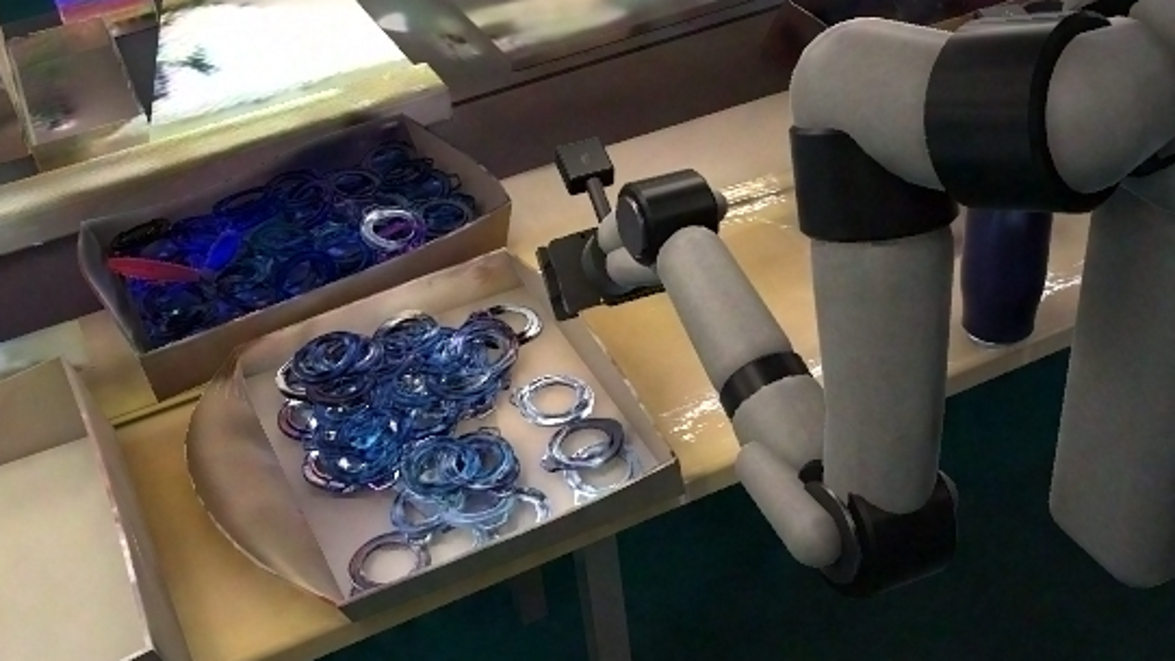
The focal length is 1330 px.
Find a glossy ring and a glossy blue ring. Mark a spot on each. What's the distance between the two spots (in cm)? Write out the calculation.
Glossy ring: at (612, 451), depth ~ 120.4 cm
Glossy blue ring: at (399, 419), depth ~ 125.2 cm
Difference across the image ~ 20.1 cm
Depth difference = 125.2 - 120.4 = 4.8 cm
Distance = sqrt(difference across the image**2 + depth difference**2) = sqrt(20.1**2 + 4.8**2) = 20.7 cm
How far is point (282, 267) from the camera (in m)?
1.41
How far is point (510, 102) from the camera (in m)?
1.81
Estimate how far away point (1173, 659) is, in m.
1.85
